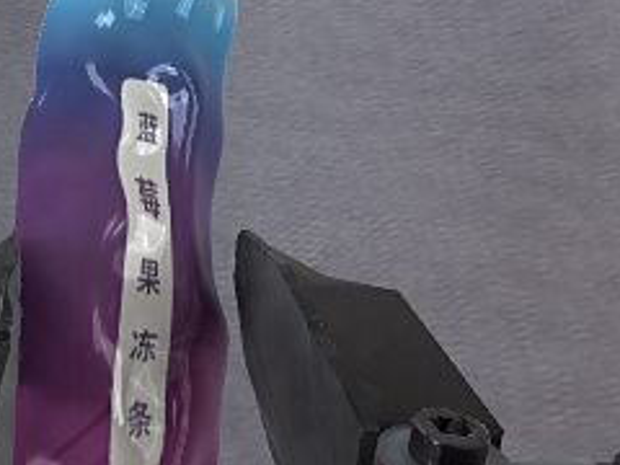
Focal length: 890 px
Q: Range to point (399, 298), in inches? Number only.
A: 4.0
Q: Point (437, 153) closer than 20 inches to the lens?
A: Yes.
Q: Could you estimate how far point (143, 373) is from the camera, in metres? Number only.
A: 0.113
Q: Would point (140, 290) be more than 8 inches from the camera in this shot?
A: No.
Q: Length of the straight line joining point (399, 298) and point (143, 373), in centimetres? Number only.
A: 3.4
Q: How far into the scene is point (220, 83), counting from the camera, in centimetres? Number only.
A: 13.7
